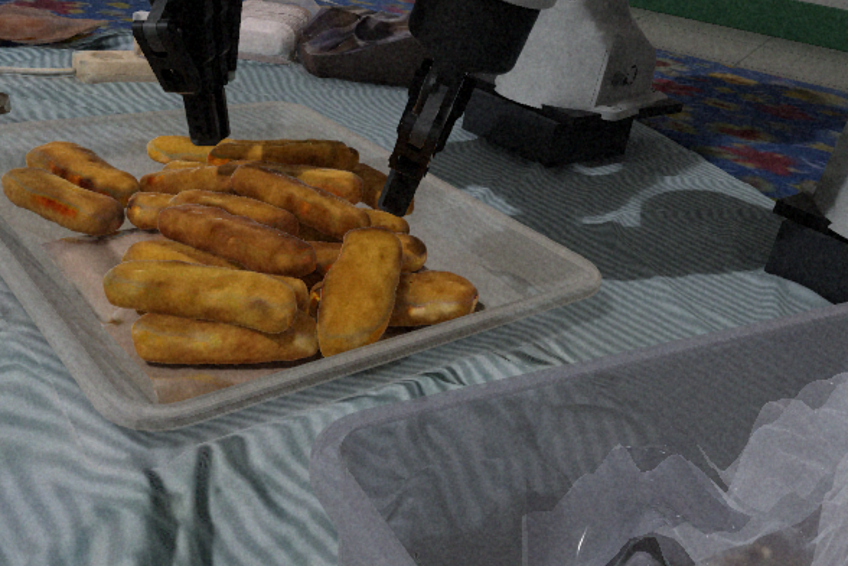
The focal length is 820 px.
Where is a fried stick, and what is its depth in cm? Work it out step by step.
Location: (140, 283)
Opposite edges: (104, 275), (296, 308)
Size in the image = √((296 - 104)² + (308 - 275)²) = 195 px
True size ≈ 11.9 cm
Depth = focal length · true size / size in the image = 820 · 11.9 / 195 = 50.0 cm
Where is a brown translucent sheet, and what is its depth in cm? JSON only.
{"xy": [0, 22], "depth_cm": 102.5}
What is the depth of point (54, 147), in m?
0.699
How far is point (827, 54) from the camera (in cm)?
191.6
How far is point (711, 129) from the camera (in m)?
1.171
